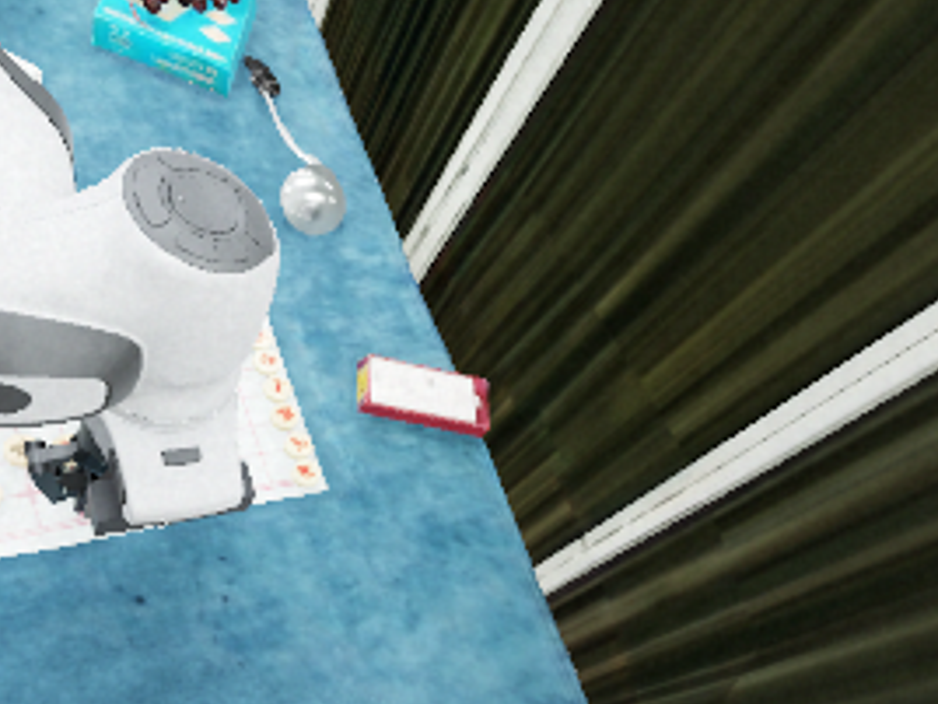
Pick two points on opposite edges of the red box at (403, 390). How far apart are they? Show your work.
Physical span ≈ 13.6 cm
Opposite edges: (357, 381), (486, 407)
Span in pixels = sqrt((486 - 357)^2 + (407 - 381)^2) = 132 px
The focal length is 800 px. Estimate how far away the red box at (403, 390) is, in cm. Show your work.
Distance from the camera = focal length * physical span / span in pixels = 800 * 13.6 / 132 = 82.4 cm
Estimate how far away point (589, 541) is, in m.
0.914
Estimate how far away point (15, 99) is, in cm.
37.9
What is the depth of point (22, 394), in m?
0.360
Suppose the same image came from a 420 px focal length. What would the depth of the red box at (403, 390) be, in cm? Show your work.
Distance from the camera = focal length * physical span / span in pixels = 420 * 13.6 / 132 = 43.3 cm
